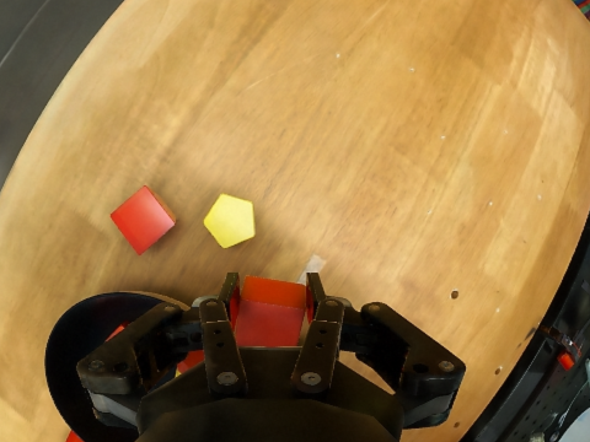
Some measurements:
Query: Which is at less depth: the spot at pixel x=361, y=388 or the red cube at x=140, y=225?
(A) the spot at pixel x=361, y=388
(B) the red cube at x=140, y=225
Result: A
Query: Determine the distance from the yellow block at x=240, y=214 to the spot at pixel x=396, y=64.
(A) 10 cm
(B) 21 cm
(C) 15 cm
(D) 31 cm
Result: B
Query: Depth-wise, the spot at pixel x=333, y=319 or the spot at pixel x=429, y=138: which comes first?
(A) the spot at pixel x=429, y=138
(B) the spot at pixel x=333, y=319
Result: B
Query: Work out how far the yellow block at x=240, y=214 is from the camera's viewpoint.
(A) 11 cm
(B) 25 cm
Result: B
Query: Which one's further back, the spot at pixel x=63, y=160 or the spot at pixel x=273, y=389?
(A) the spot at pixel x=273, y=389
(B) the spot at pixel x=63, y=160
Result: B
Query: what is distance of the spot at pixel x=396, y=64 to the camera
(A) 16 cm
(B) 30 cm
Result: B
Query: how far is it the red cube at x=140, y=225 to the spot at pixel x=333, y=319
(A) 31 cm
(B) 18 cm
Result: B
